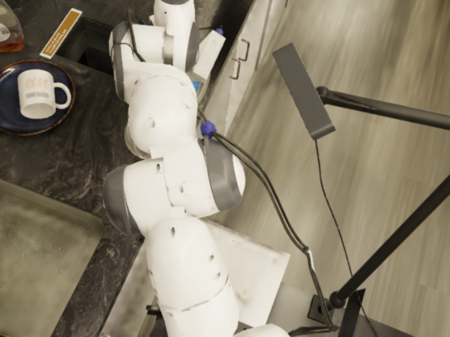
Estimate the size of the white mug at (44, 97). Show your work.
Real span ≈ 11.9 cm
Edges: (42, 69), (47, 117)
Span in the image = √((47 − 42)² + (117 − 69)²) = 48 px
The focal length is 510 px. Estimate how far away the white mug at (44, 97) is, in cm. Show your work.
Distance from the camera = focal length × real span / span in the image = 510 × 11.9 / 48 = 126.4 cm
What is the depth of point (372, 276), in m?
2.102
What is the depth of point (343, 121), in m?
2.414
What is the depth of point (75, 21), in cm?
142.8
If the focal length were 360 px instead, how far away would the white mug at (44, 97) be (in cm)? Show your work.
Distance from the camera = focal length × real span / span in the image = 360 × 11.9 / 48 = 89.2 cm
